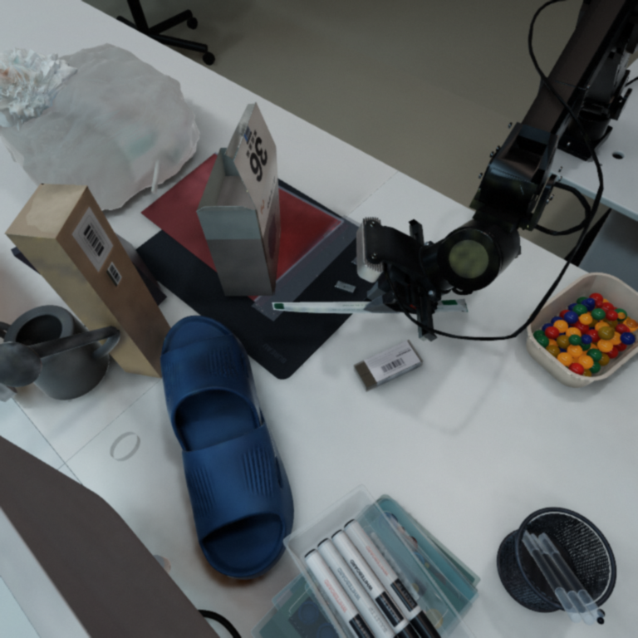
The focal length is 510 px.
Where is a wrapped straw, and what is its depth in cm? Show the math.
Location: (343, 307)
Endpoints: (273, 307), (363, 307)
Size in pixels = 363 - 273 = 90 px
Real size: about 12.1 cm
Depth = focal length * real size / size in pixels = 510 * 12.1 / 90 = 68.6 cm
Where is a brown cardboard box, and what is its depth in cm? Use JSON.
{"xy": [83, 237], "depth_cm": 51.5}
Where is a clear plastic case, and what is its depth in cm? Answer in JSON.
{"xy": [372, 521], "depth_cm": 54.2}
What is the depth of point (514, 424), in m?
0.66
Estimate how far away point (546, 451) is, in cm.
63.4
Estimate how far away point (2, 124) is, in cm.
82.1
